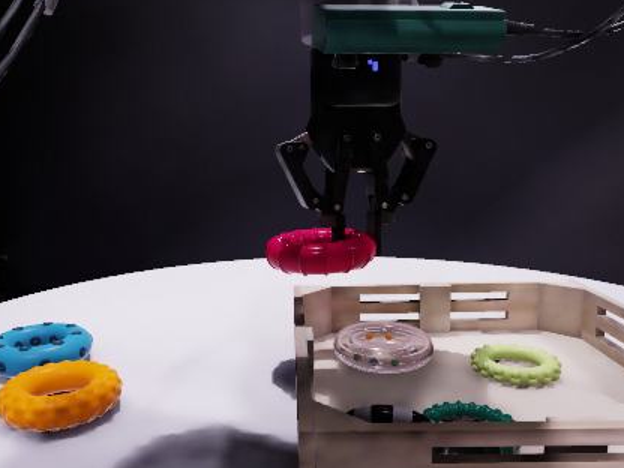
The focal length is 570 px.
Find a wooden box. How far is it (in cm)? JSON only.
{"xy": [612, 404], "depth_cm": 40.4}
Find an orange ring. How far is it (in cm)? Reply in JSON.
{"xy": [68, 410], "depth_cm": 39.0}
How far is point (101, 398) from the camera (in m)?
0.406
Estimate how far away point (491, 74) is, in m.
1.488
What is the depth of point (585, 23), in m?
1.430
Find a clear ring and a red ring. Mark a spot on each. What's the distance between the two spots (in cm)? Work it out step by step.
Clear ring: pixel (407, 347), depth ≈ 46.5 cm
Red ring: pixel (348, 257), depth ≈ 44.9 cm
Difference across the image ≈ 8.9 cm
Depth difference = 46.5 - 44.9 = 1.6 cm
Distance = √(difference across the image² + depth difference²) = √(8.9² + 1.6²) = 9.0 cm
